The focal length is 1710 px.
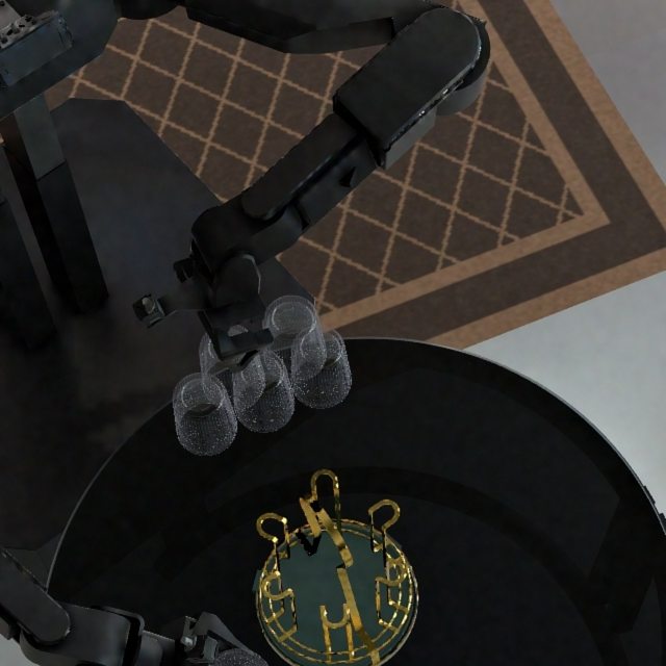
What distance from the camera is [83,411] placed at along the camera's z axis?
244.8 cm

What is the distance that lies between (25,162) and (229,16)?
457mm

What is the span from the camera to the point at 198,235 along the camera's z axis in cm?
185.9

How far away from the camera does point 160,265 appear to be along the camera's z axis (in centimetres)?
256.3

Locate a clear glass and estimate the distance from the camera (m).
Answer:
(298,347), 2.057 m

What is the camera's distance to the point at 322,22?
186.2cm

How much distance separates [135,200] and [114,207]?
0.03 metres

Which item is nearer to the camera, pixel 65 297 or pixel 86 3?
pixel 86 3

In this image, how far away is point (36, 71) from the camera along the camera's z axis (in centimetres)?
186.3

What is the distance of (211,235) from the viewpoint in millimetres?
1844

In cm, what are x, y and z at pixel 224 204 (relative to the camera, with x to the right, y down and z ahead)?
(-11.8, -14.0, 185.6)

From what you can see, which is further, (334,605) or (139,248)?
(139,248)

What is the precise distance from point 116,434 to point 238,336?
561 millimetres

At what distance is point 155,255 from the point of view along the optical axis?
2.57 metres

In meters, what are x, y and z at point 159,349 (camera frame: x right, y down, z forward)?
(-0.253, 0.024, 2.493)

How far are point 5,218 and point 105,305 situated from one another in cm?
33.4

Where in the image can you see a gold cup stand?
(366, 588)

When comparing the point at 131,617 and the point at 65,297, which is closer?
the point at 131,617

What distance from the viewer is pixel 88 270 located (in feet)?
8.04
